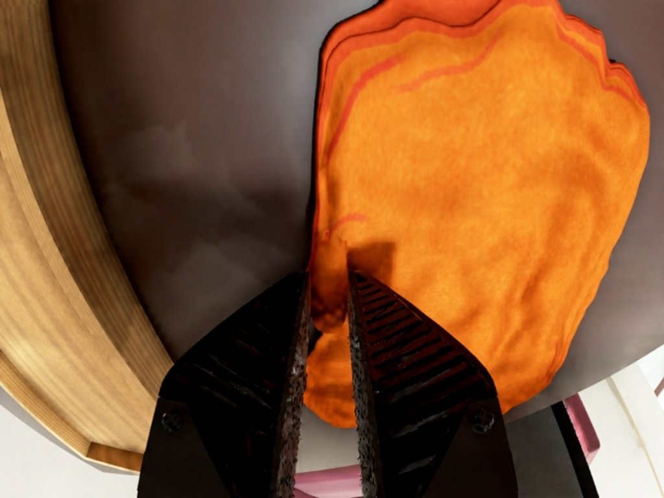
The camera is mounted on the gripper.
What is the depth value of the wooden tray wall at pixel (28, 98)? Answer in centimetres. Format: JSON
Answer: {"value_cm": 6.0}
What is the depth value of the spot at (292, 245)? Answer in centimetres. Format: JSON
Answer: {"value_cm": 10.8}
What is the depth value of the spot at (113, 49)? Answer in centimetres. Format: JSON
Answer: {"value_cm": 7.0}
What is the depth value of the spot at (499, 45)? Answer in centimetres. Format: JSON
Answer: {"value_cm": 6.7}
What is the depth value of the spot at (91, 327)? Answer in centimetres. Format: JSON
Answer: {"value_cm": 9.7}
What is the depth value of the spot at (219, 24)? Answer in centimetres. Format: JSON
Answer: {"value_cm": 6.9}
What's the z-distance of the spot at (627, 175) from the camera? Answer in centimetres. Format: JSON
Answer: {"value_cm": 8.6}
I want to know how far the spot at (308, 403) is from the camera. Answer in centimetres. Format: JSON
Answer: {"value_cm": 15.9}
